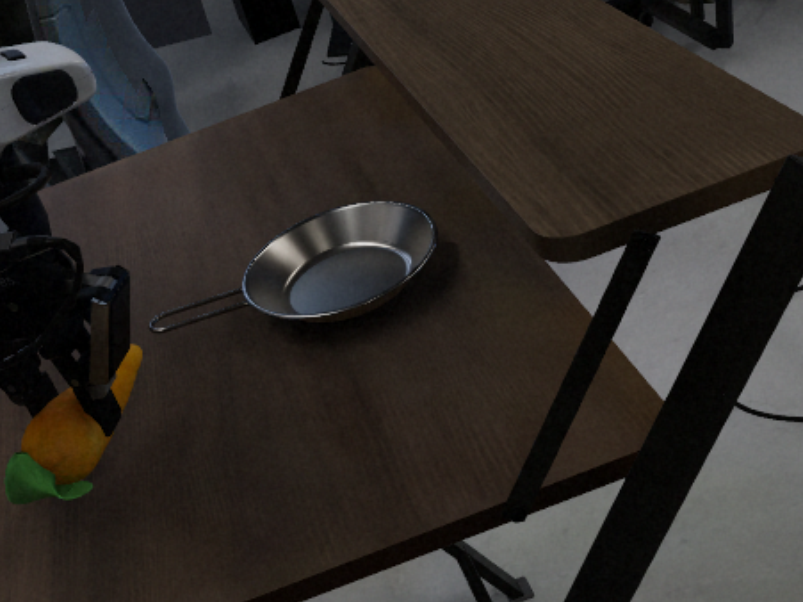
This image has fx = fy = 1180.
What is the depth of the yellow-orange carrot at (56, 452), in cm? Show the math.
Physical span ≈ 4.3 cm
Endpoints: (23, 435), (92, 471)
Span in the image = √((92 − 23)² + (471 − 435)²) = 78 px
Distance from the camera = focal length × physical span / span in the image = 1180 × 4.3 / 78 = 65.1 cm
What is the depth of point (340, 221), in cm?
85.0
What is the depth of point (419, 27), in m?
0.81
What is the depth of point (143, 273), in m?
0.92
